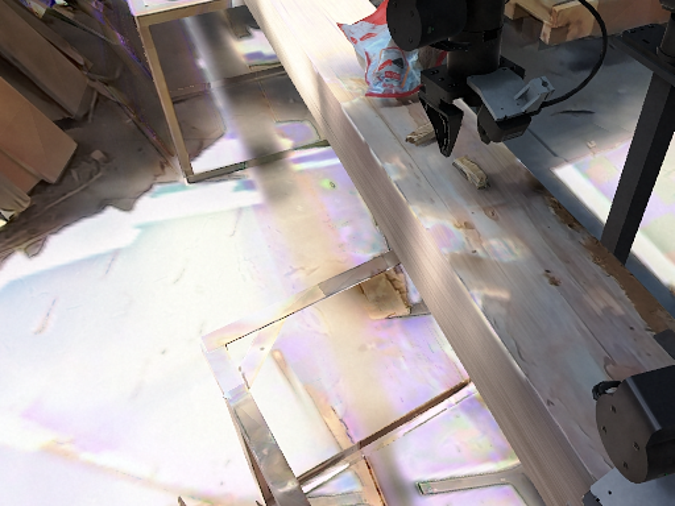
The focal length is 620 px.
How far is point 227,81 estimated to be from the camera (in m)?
2.30

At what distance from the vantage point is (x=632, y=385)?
1.235 feet

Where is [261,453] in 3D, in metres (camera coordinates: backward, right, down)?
(-0.708, -0.086, 0.229)

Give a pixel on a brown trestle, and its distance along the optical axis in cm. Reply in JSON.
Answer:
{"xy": [276, 475], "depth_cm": 68.9}

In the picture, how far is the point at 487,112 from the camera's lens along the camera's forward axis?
647 millimetres

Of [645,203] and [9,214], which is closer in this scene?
[645,203]

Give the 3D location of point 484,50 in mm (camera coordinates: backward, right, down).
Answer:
(-657, 155, -214)

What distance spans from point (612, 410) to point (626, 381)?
0.03 meters

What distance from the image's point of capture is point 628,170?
3.663ft

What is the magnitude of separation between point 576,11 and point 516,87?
1.65 m

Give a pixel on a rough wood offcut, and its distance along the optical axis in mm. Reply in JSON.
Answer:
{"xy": [481, 179], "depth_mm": 791}

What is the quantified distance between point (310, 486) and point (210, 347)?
545 millimetres

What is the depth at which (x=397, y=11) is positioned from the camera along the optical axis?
61.2 cm

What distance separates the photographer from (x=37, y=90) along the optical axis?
2.09 meters

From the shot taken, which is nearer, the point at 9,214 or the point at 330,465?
the point at 330,465

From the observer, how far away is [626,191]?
44.76 inches

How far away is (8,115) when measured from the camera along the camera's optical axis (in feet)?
6.10

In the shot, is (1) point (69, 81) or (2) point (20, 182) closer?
(2) point (20, 182)

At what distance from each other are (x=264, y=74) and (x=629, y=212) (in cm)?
155.0
